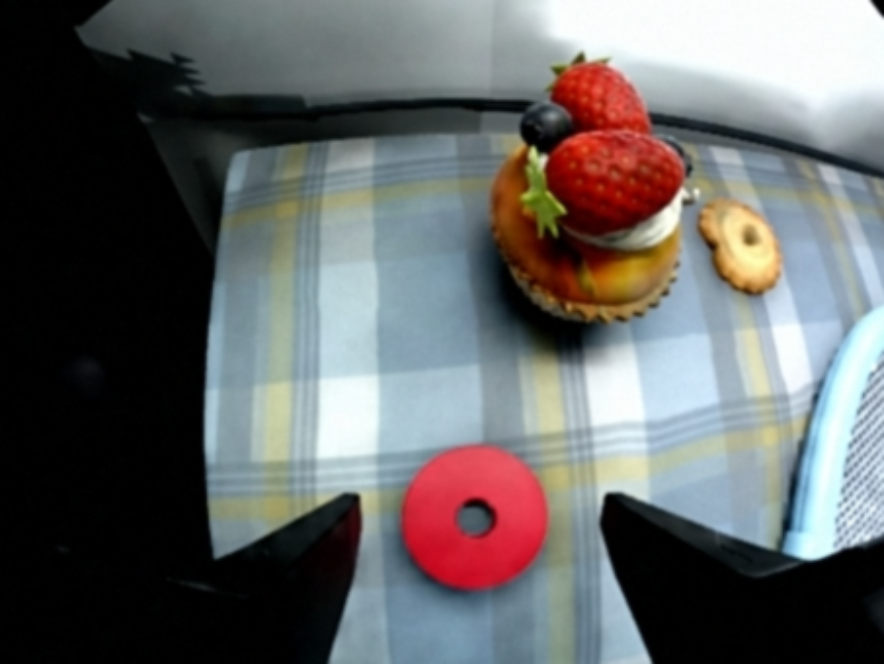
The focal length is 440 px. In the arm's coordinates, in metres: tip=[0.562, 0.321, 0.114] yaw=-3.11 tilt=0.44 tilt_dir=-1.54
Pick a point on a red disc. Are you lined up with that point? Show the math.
Red disc: at (436, 512)
Spot straight below the gripper: (475, 506)
Error right in the picture ≈ -0.012 m
Error up in the picture ≈ -0.002 m
Picture right, in the arm's axes = (cos(yaw), sin(yaw)) = (cos(-3.11), sin(-3.11)) = (-1.000, -0.032)
Picture up, in the arm's axes = (-sin(yaw), cos(yaw)) = (0.032, -1.000)
Move = error right × picture right + error up × picture up = -0.012 × (-1.000, -0.032) + (-0.002) × (0.032, -1.000) = (0.012, 0.002) m
New position = tip + move = (0.562, 0.321) + (0.012, 0.002) = (0.574, 0.323) m
Distance to move = √(0.012² + 0.002²) = 0.012 m
Lined up (within 0.02 m)? 0.012 < 0.02, so yes
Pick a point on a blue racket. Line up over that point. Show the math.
Blue racket: at (828, 469)
Spot straight below the gripper: (475, 506)
Error right in the picture ≈ 0.132 m
Error up in the picture ≈ 0.004 m
Picture right, in the arm's axes = (cos(yaw), sin(yaw)) = (cos(-3.11), sin(-3.11)) = (-1.000, -0.032)
Picture up, in the arm's axes = (-sin(yaw), cos(yaw)) = (0.032, -1.000)
Move = error right × picture right + error up × picture up = 0.132 × (-1.000, -0.032) + 0.004 × (0.032, -1.000) = (-0.132, -0.008) m
New position = tip + move = (0.562, 0.321) + (-0.132, -0.008) = (0.430, 0.313) m
Distance to move = √((-0.132)² + (-0.008)²) = 0.132 m
Lined up before moving (within 0.02 m)? 0.132 ≥ 0.02, so no
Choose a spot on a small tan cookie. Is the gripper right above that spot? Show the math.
Small tan cookie: at (719, 221)
Spot straight below the gripper: (475, 506)
Error right in the picture ≈ 0.101 m
Error up in the picture ≈ 0.108 m
Picture right, in the arm's axes = (cos(yaw), sin(yaw)) = (cos(-3.11), sin(-3.11)) = (-1.000, -0.032)
Picture up, in the arm's axes = (-sin(yaw), cos(yaw)) = (0.032, -1.000)
Move = error right × picture right + error up × picture up = 0.101 × (-1.000, -0.032) + 0.108 × (0.032, -1.000) = (-0.098, -0.111) m
New position = tip + move = (0.562, 0.321) + (-0.098, -0.111) = (0.464, 0.210) m
Distance to move = √((-0.098)² + (-0.111)²) = 0.148 m
Lined up (within 0.02 m)? 0.148 ≥ 0.02, so no
